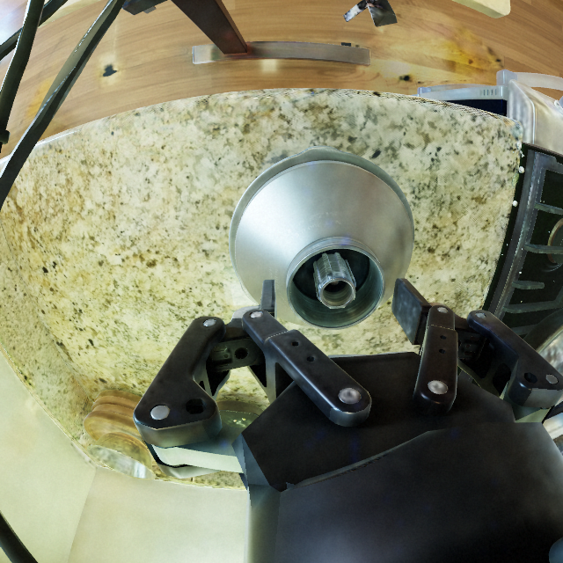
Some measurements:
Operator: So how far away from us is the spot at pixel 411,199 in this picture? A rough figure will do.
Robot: Roughly 29 cm from the viewpoint.
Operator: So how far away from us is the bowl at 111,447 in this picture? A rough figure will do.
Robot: Roughly 37 cm from the viewpoint.
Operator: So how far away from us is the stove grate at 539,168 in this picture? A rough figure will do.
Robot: Roughly 23 cm from the viewpoint.
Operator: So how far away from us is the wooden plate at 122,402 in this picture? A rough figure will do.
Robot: Roughly 44 cm from the viewpoint.
